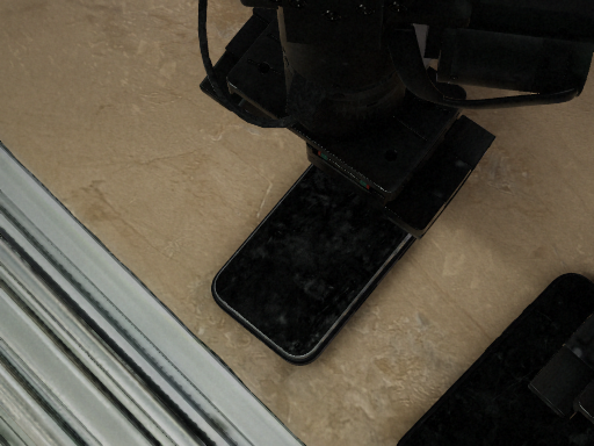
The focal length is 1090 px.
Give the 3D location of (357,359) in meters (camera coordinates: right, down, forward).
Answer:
(0.035, 0.078, 0.622)

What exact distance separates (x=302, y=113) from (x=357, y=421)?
0.678ft

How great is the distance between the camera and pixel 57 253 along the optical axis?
0.68 meters

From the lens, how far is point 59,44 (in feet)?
2.29

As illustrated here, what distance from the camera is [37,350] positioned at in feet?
2.09

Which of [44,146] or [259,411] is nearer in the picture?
[259,411]

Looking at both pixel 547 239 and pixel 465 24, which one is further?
pixel 547 239

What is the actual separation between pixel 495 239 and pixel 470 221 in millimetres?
18

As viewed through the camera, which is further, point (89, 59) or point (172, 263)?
point (89, 59)

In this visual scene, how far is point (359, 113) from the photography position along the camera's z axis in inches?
19.26

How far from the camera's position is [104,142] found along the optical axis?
26.54 inches

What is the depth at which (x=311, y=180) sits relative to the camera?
25.09 inches

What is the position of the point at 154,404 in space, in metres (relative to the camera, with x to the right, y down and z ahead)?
(-0.081, 0.104, 0.623)

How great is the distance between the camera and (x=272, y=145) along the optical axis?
0.67 metres

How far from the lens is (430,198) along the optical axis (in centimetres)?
52.8

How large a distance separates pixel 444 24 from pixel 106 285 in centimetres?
33.0

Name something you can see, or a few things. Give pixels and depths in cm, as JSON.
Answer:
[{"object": "phone case", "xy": [330, 339], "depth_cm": 61.4}]
